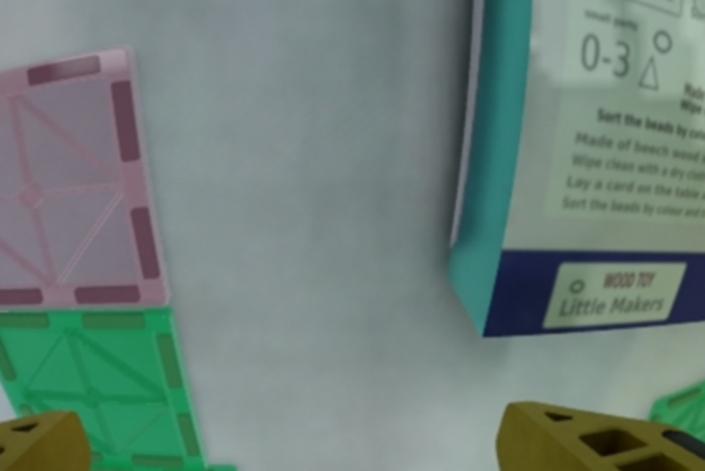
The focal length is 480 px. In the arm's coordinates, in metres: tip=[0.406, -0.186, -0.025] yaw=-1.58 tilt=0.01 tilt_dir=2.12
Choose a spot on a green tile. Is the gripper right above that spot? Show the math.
Green tile: pixel (121, 377)
Spot straight below the gripper: (292, 297)
Error right in the image ~ -0.057 m
Error up in the image ~ -0.027 m
Image right, in the arm's axes = (cos(yaw), sin(yaw)) = (cos(-1.58), sin(-1.58)) = (-0.009, -1.000)
Image up, in the arm's axes = (-sin(yaw), cos(yaw)) = (1.000, -0.009)
Move = error right * image right + error up * image up = -0.057 * (-0.009, -1.000) + (-0.027) * (1.000, -0.009) = (-0.026, 0.057) m
New position = tip + move = (0.406, -0.186) + (-0.026, 0.057) = (0.380, -0.129) m
Distance to move = sqrt((-0.026)**2 + 0.057**2) = 0.063 m
Lined up (within 0.02 m)? 0.063 >= 0.02, so no
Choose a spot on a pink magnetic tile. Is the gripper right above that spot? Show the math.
Pink magnetic tile: pixel (58, 223)
Spot straight below the gripper: (292, 297)
Error right in the image ~ -0.065 m
Error up in the image ~ 0.028 m
Image right, in the arm's axes = (cos(yaw), sin(yaw)) = (cos(-1.58), sin(-1.58)) = (-0.009, -1.000)
Image up, in the arm's axes = (-sin(yaw), cos(yaw)) = (1.000, -0.009)
Move = error right * image right + error up * image up = -0.065 * (-0.009, -1.000) + 0.028 * (1.000, -0.009) = (0.029, 0.065) m
New position = tip + move = (0.406, -0.186) + (0.029, 0.065) = (0.435, -0.121) m
Distance to move = sqrt(0.029**2 + 0.065**2) = 0.071 m
Lined up (within 0.02 m)? 0.071 >= 0.02, so no
